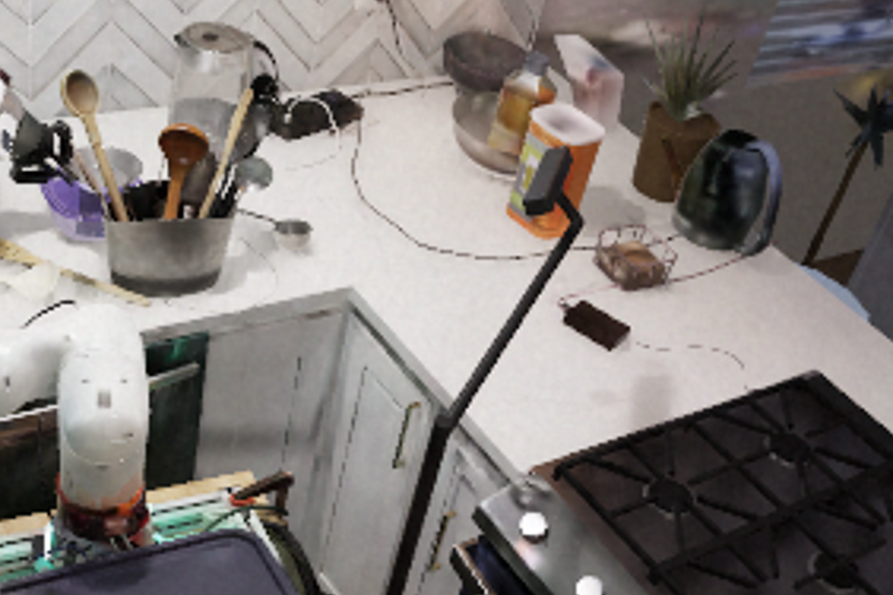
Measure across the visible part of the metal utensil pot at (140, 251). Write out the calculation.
Real span ~ 19.5 cm
Edges: (104, 226), (224, 256)
Span in pixels = sqrt((224 - 104)**2 + (256 - 226)**2) = 124 px
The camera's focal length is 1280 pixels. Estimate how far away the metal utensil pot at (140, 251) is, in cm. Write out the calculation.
Distance from the camera = focal length * real span / span in pixels = 1280 * 19.5 / 124 = 201.3 cm
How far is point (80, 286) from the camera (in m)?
2.075
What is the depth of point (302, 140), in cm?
257.0
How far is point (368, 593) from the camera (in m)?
2.533
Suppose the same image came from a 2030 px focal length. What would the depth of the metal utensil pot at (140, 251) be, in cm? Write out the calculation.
Distance from the camera = focal length * real span / span in pixels = 2030 * 19.5 / 124 = 319.2 cm
